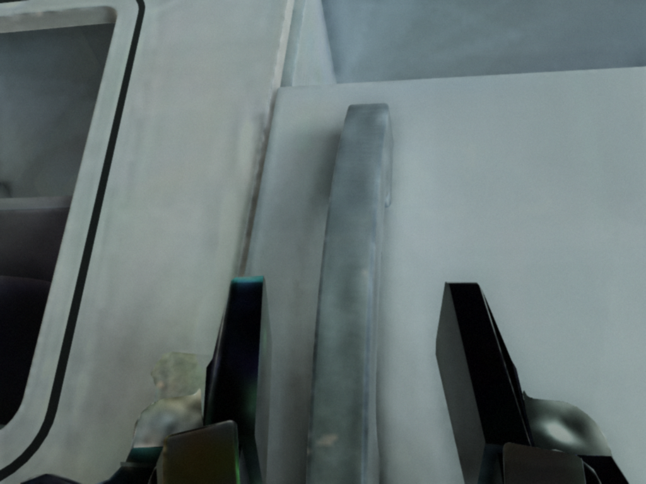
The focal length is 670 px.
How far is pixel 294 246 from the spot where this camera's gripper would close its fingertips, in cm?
5.9

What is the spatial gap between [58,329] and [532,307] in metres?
0.129

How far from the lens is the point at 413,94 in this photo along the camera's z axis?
8.68 inches

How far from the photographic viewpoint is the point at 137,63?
0.826 ft

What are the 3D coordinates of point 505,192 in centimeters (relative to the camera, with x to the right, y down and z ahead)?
(5.2, -1.4, 19.1)

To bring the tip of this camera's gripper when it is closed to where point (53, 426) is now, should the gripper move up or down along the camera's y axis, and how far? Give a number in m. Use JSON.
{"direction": "down", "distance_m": 0.034}

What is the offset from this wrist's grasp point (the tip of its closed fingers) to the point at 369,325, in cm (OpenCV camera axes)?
(0.3, 0.4, 0.5)

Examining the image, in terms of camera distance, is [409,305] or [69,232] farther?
[69,232]

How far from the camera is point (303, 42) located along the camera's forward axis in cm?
27.2

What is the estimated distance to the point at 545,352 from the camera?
0.530ft

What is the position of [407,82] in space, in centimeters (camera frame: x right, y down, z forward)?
(2.9, -5.4, 22.4)

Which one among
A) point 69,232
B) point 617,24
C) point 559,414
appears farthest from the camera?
point 617,24

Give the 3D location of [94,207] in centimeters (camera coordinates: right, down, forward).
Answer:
(-7.3, -1.1, 21.2)

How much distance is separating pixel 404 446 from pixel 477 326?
4.9cm

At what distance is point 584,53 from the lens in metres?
0.331

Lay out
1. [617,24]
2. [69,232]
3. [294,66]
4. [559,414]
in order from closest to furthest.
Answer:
[559,414]
[69,232]
[294,66]
[617,24]

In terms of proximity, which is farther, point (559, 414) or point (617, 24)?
point (617, 24)

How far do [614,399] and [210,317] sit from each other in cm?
10.3

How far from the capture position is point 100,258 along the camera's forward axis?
0.656 feet

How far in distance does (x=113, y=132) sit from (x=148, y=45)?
0.046 metres

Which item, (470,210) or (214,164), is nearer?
(470,210)

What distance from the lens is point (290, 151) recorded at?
21.4 cm

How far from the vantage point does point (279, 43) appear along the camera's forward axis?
24.5 cm

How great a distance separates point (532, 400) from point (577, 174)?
0.103 metres

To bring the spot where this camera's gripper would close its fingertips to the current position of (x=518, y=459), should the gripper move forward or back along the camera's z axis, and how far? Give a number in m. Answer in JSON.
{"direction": "back", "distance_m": 0.050}

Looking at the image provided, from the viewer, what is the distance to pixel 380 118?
0.611 feet

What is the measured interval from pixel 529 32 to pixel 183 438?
0.294 m
